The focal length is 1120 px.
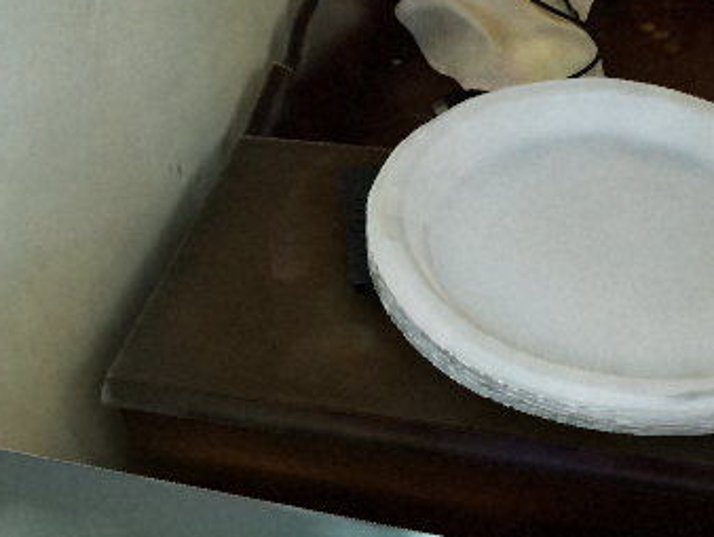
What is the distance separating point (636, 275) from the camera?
23.05 inches

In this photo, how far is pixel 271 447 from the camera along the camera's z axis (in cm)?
59.8

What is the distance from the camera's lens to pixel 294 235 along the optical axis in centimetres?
67.2

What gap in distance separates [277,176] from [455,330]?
0.24 m

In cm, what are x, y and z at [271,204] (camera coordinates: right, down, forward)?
(-5.3, -4.0, 69.7)

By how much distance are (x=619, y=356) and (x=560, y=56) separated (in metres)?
0.47

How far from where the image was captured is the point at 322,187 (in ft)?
2.32

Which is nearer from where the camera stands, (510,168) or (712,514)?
(712,514)

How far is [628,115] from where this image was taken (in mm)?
669

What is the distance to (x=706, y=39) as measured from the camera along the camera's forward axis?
40.60 inches

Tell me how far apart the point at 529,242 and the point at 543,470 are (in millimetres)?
130

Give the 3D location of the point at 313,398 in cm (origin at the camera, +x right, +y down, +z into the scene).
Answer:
(-2.2, 6.7, 57.1)

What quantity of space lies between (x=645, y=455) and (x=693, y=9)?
0.66 meters

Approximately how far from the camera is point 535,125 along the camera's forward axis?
666mm

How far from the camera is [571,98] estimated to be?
0.67 meters

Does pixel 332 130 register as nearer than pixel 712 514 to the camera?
No

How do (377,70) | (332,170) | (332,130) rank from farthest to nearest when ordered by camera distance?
(377,70)
(332,130)
(332,170)
